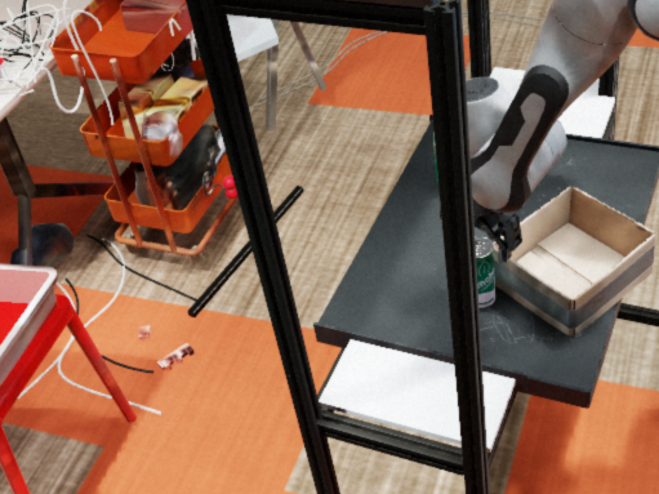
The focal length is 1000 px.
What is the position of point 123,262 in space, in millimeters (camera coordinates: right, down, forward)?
(-630, 47, 3030)

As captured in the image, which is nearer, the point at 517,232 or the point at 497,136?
the point at 497,136

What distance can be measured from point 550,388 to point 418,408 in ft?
0.712

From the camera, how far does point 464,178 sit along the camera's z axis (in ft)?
3.765

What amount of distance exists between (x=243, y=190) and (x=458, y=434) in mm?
559

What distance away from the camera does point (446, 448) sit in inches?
62.71

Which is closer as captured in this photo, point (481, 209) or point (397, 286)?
point (481, 209)

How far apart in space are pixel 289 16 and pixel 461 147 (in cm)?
23.9

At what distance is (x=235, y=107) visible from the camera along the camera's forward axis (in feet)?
3.975

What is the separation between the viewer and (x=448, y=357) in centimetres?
169.1

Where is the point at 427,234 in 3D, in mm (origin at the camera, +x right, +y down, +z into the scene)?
(189, -25, 1928)

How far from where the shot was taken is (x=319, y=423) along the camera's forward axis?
1.661 m

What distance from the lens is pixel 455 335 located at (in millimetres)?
1338

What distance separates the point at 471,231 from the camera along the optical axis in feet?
4.006

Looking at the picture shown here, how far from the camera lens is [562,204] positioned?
1.833 m

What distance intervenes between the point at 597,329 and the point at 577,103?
65.3cm

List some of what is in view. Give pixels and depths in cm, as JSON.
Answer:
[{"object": "box", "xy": [588, 265], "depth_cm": 179.6}]

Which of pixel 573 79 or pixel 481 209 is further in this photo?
pixel 481 209
